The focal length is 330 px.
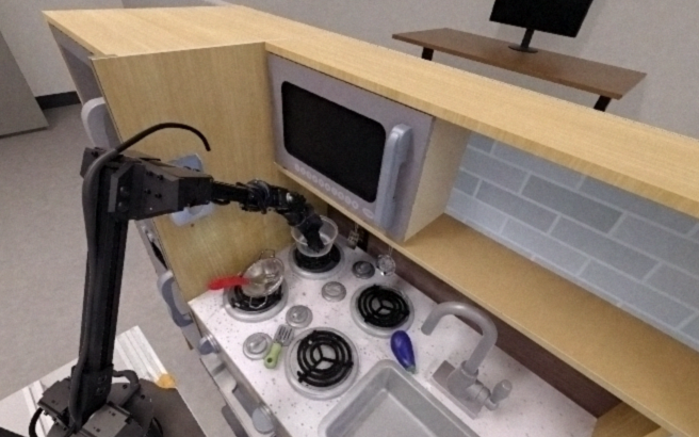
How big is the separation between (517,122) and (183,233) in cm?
53.5

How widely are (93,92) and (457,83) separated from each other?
1.831 ft

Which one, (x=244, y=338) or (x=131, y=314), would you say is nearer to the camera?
(x=244, y=338)

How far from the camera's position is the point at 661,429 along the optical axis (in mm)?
375

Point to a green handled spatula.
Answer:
(274, 354)

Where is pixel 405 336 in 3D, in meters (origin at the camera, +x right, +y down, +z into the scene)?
(0.103, 0.217, 0.596)

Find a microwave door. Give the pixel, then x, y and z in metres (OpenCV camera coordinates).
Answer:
(343, 157), at (-0.008, -0.093, 0.513)

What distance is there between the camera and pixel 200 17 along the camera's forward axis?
0.629 m

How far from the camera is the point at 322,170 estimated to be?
0.564 meters

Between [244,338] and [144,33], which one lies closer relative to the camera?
[144,33]

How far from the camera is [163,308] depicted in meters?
1.333

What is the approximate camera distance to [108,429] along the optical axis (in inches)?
12.28

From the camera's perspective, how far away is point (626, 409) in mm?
477

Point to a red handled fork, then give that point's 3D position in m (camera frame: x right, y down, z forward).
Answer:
(222, 284), at (-0.252, 0.132, 0.650)

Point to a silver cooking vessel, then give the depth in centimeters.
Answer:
(274, 265), 69.6 centimeters

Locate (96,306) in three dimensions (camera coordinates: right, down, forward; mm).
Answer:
(-230, 81, 298)

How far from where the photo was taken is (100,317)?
11.87 inches

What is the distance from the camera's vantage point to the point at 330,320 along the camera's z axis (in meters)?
0.656

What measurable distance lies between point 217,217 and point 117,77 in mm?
273

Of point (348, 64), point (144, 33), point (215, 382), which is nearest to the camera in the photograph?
point (348, 64)

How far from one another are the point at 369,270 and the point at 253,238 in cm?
26.9

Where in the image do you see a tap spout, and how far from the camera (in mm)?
[489, 328], 447 mm

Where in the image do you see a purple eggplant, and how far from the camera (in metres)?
[405,350], 0.580 metres
